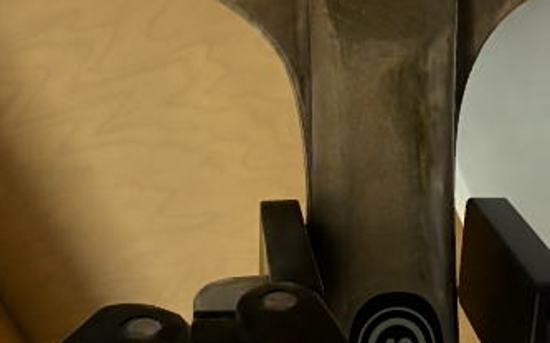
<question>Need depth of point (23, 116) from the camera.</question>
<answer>about 39.6 centimeters</answer>
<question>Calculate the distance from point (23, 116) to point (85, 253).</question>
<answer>about 6.9 centimeters</answer>
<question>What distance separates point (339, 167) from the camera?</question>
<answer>about 15.4 centimeters</answer>
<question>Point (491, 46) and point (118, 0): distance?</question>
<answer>about 19.7 centimeters</answer>
